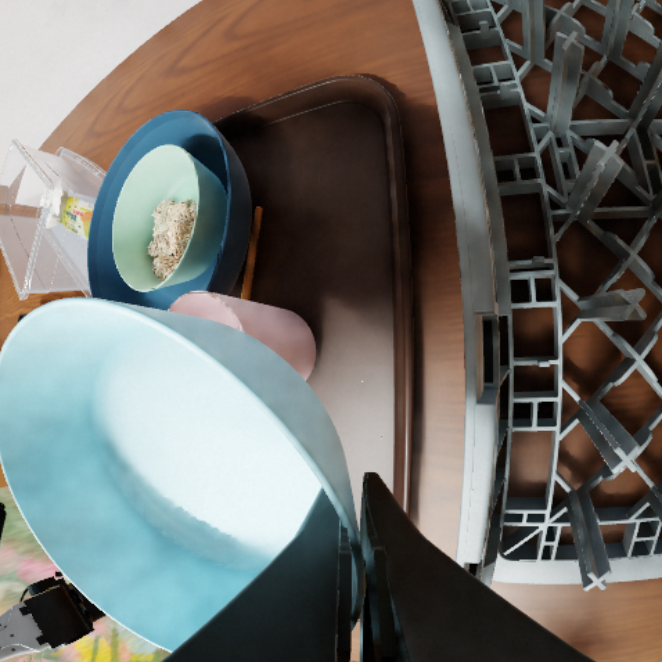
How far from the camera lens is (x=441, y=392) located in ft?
0.725

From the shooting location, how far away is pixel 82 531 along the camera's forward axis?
0.105 metres

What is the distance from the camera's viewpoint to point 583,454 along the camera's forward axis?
0.180 meters

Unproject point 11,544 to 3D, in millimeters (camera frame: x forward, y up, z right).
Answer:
(637, -591, -866)

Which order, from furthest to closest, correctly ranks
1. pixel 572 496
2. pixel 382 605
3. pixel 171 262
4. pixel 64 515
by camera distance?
1. pixel 171 262
2. pixel 572 496
3. pixel 64 515
4. pixel 382 605

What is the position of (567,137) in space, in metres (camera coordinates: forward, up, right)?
(0.161, 0.107, 0.132)

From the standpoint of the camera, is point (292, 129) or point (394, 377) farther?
point (292, 129)

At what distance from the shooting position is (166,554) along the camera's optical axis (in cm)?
12.0

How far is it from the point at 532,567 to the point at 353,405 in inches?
6.30

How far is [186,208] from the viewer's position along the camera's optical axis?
0.277 m

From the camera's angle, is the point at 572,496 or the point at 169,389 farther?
the point at 572,496

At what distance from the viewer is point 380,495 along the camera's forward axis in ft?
0.239

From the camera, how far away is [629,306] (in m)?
0.096

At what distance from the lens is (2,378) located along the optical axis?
0.255 feet

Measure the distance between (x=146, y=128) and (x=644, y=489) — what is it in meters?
0.466

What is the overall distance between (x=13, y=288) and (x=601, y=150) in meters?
0.933

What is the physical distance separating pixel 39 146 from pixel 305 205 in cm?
72.5

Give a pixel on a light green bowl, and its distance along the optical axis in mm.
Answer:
(176,164), 279 mm
